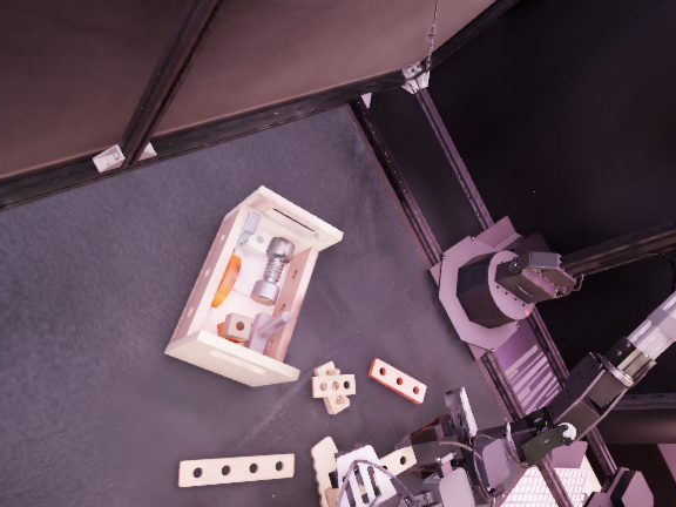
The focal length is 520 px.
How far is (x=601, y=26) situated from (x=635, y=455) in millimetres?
1883

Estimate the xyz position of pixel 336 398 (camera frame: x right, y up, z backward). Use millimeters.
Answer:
(-2, -210, -749)

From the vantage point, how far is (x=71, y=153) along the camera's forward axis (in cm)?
60.1

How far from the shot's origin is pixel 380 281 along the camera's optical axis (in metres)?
0.860

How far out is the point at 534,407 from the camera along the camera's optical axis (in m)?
0.986

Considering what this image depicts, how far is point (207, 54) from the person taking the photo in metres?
0.527

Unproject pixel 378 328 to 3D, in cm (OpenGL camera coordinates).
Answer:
(6.6, -12.1, -83.3)

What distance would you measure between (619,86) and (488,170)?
311 mm

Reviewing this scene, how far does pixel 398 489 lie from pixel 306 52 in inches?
25.12

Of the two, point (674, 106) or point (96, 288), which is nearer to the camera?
point (96, 288)

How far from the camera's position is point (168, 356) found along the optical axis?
0.652 meters

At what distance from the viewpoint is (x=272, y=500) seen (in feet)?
2.214

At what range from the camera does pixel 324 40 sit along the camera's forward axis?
64.4 centimetres

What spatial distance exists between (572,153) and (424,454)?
56.7cm

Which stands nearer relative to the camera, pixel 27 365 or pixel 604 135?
pixel 27 365

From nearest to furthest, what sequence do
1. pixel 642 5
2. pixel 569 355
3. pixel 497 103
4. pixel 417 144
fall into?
1. pixel 642 5
2. pixel 497 103
3. pixel 417 144
4. pixel 569 355

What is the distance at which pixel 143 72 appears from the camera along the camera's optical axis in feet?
1.639

